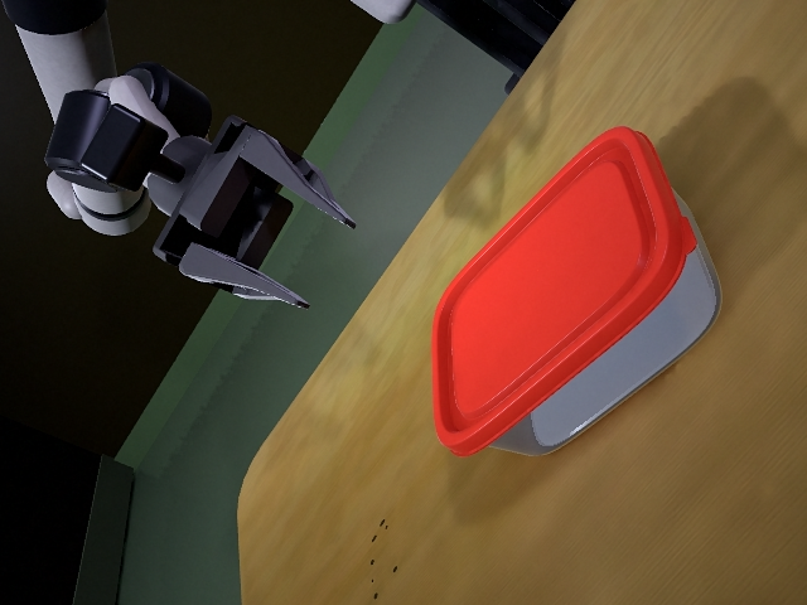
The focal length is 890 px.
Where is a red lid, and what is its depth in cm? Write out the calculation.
Pixel: (505, 366)
Endpoints: (433, 413), (668, 179)
Size in the image = sqrt((668 - 433)**2 + (413 - 179)**2) = 332 px
Physical size ~ 15.4 cm
Distance = focal length * physical size / size in the image = 890 * 15.4 / 332 = 41.3 cm
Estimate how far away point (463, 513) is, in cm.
46.4
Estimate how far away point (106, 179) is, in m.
0.494
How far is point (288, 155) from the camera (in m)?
0.567
